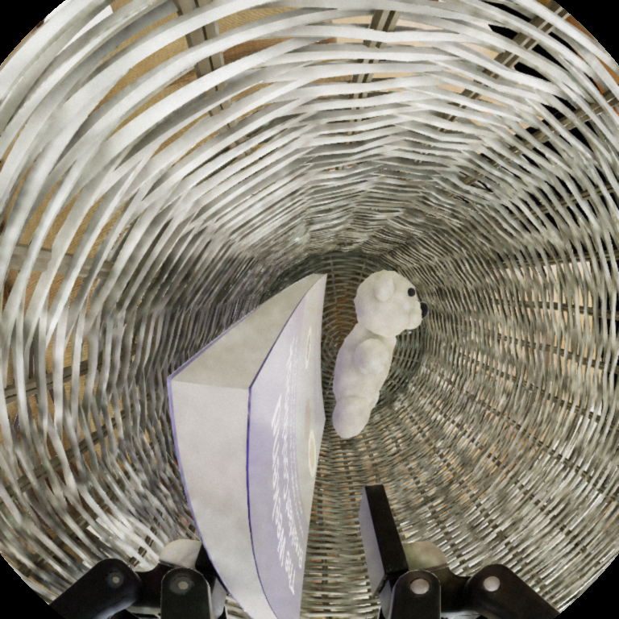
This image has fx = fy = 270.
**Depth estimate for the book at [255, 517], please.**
1.6 inches.

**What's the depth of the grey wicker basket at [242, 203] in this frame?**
3.1 inches.

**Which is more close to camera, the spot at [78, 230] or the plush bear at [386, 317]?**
The plush bear at [386, 317].

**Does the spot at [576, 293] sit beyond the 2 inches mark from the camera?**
Yes.

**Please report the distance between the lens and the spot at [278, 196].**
3.5 inches.

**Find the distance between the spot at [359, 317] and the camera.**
8.0 inches.

